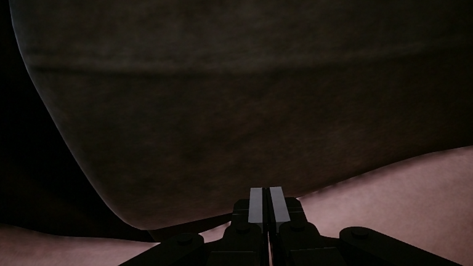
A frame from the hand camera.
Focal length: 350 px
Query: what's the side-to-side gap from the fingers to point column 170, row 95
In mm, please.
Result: left by 42 millimetres
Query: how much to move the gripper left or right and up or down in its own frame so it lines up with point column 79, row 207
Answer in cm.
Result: left by 12.6 centimetres and down by 3.4 centimetres
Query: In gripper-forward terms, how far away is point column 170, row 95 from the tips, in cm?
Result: approx. 0.8 centimetres
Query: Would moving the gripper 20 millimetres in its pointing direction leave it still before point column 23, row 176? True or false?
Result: true
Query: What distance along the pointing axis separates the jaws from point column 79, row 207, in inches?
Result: approx. 3.1 inches
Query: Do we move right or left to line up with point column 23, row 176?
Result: left
